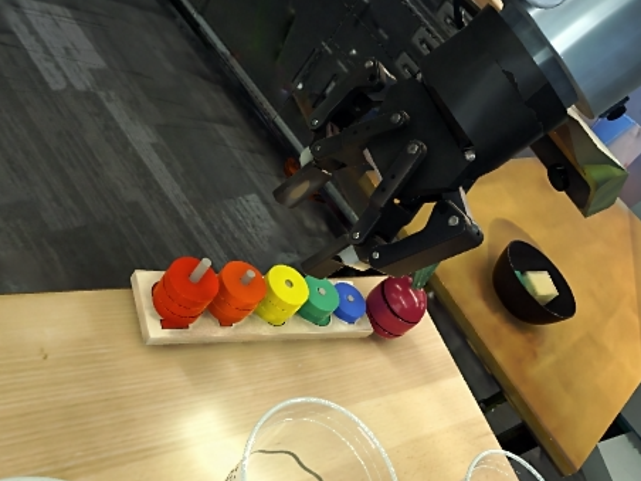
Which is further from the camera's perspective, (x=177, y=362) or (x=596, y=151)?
(x=177, y=362)

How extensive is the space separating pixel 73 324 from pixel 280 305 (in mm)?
145

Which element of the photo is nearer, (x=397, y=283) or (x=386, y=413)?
(x=386, y=413)

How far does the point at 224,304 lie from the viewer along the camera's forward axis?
40.4 cm

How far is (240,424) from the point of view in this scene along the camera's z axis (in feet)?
1.267

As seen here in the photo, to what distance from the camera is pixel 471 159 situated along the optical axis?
11.93 inches

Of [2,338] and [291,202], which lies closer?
[2,338]

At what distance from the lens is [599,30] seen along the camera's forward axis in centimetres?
25.9

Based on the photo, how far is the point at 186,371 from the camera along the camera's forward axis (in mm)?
388

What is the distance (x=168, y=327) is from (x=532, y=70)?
273mm

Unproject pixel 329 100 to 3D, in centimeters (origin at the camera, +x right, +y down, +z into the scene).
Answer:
(0.6, -8.9, 36.7)

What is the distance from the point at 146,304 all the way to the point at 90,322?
0.039 m

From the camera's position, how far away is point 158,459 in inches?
13.33

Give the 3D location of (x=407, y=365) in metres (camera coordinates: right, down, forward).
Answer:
(0.082, 0.118, 0.528)

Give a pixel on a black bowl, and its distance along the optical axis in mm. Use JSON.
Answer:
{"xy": [519, 308], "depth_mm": 988}

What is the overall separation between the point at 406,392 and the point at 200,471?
0.218 m

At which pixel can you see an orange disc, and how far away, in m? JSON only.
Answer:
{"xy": [229, 273], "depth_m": 0.408}

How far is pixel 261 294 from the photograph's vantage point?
0.414m

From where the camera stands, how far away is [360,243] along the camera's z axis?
0.325m
